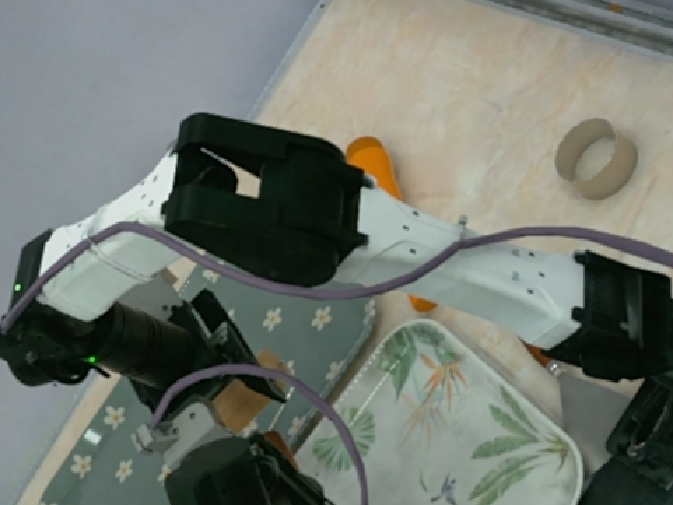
Operator: Is point (16, 88) or the metal ring cutter at (610, 172) the nearer one?
[A] point (16, 88) [B] the metal ring cutter at (610, 172)
Robot: [B]
Operator: how far between point (273, 209) and the metal ring cutter at (610, 172)
[A] 28 cm [B] 45 cm
Robot: [B]
Operator: How far away does point (53, 112) sit from the point where this was shot?
[A] 245 cm [B] 175 cm
Robot: [B]
